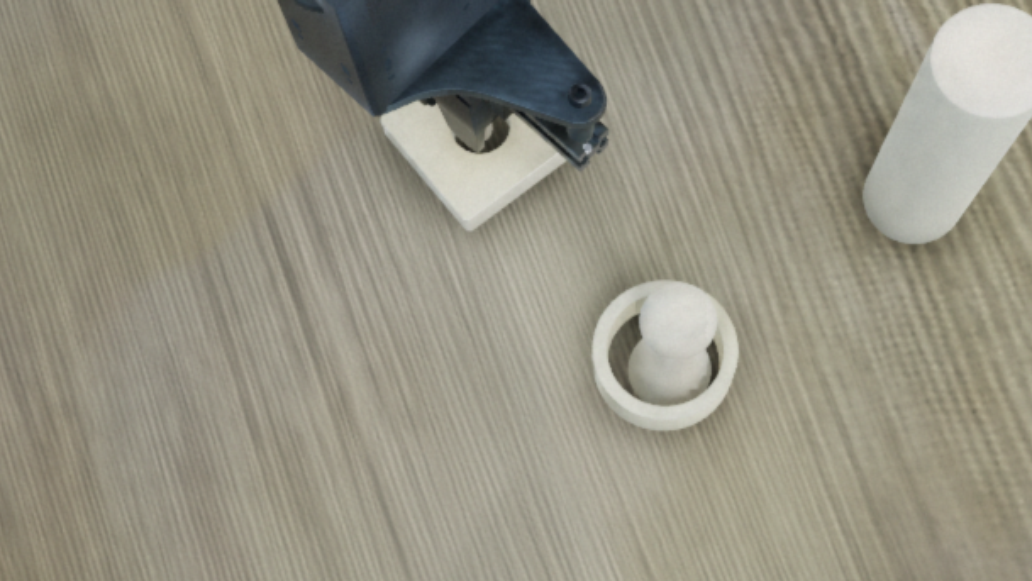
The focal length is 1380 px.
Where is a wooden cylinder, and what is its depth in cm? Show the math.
Pixel: (954, 126)
Edge pixels: (908, 90), (1003, 157)
Size in pixels = √((1003 − 908)² + (157 − 90)²) = 116 px
Physical size ≈ 2.9 cm
Depth = focal length × physical size / size in pixels = 1380 × 2.9 / 116 = 34.5 cm
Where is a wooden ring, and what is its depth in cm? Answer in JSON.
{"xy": [685, 415], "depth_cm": 38.4}
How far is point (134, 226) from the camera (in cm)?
42.4
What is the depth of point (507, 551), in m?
0.396
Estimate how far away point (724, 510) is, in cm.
39.4
